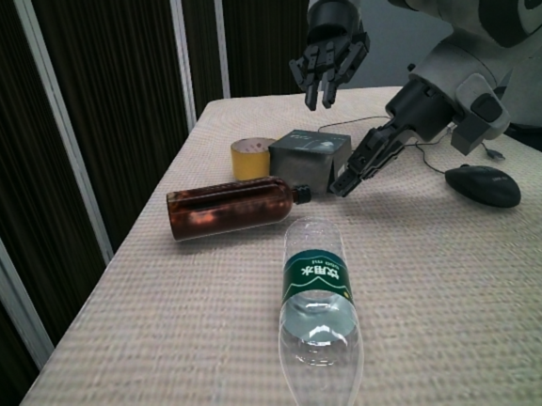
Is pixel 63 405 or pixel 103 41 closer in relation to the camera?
pixel 63 405

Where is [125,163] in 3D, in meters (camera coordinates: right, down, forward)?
(-0.486, -0.133, 1.071)

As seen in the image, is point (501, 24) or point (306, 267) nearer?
point (306, 267)

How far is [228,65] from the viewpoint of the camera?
1787 mm

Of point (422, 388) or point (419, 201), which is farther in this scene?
point (419, 201)

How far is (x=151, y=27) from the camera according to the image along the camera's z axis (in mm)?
1054

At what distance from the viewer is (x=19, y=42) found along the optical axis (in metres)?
0.679

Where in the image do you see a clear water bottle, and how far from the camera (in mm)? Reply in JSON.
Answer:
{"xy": [317, 371], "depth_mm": 216}

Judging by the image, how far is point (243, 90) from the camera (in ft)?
6.126

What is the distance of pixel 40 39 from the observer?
0.794 meters

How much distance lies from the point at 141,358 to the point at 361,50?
52.0cm

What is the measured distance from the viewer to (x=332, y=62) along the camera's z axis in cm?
54.5

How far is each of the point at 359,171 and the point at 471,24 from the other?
18.8 cm

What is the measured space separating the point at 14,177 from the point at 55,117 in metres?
0.338

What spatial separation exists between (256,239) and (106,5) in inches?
34.48

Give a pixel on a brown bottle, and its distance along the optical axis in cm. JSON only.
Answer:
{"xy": [192, 221], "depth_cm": 40.5}

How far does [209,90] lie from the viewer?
1.564 metres

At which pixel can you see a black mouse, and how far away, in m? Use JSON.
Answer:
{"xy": [470, 179], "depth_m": 0.503}

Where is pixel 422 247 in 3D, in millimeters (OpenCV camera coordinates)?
(181, 54, 417)

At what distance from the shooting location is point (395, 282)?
36.5 cm
